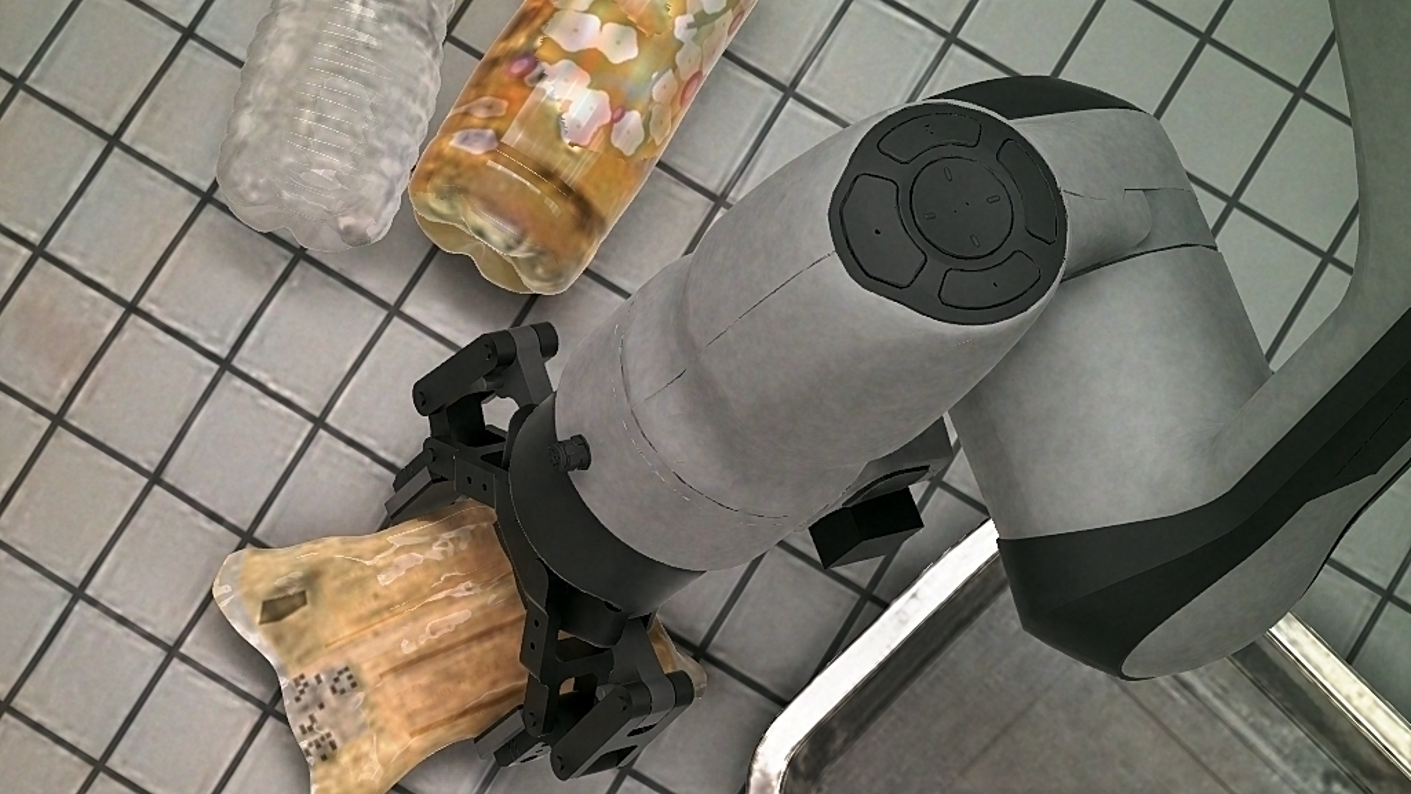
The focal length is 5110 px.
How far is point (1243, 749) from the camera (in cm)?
173.9
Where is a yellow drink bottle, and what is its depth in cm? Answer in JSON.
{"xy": [535, 116], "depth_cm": 172.3}
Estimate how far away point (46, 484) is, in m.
1.75
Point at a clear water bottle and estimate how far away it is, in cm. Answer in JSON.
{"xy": [374, 76], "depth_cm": 173.1}
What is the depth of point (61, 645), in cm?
174.1
